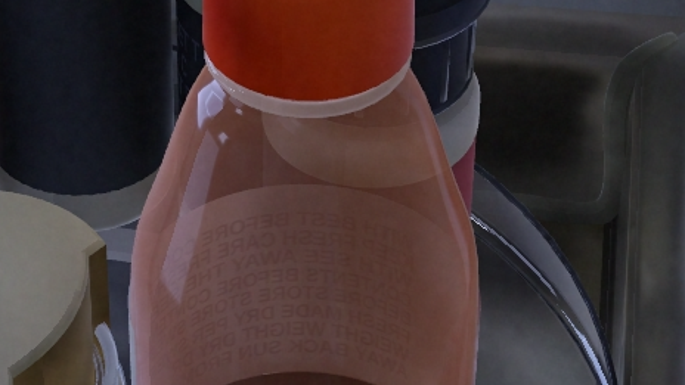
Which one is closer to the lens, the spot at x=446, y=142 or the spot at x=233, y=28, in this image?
spot at x=233, y=28

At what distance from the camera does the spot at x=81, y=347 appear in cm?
39.8

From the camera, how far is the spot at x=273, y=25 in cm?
39.0

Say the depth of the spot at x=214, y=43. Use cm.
40.0

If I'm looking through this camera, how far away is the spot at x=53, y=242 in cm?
40.2

